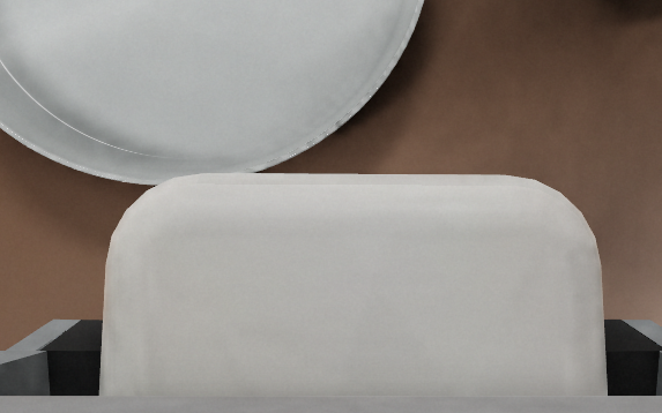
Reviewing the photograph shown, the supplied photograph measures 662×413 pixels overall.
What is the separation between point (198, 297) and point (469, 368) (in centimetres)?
3.8

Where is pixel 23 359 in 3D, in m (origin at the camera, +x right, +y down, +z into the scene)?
(-0.043, 0.022, 0.082)

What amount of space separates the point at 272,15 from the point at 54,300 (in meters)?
0.13

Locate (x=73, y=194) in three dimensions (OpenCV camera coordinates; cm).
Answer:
(-9.6, -0.5, 21.7)

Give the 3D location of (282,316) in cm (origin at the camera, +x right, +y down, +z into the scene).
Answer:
(-0.6, 1.5, 7.7)

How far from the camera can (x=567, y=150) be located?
0.22 metres

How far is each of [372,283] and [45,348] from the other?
0.05 metres

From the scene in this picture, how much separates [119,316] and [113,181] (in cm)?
15.1

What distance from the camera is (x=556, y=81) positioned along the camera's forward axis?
222 mm

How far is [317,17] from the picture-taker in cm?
22.1

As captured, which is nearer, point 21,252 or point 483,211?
point 483,211

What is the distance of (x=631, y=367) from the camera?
0.276 feet

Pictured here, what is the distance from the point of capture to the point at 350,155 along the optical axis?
0.22 metres

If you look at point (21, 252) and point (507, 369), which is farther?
point (21, 252)

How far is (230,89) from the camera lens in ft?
0.71

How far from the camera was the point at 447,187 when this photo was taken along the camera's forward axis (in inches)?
3.23

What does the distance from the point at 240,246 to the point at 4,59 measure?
7.44 inches

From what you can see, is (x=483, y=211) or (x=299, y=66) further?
(x=299, y=66)

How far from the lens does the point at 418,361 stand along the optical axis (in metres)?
0.08

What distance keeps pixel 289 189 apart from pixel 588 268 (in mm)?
43

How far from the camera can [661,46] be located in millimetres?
224
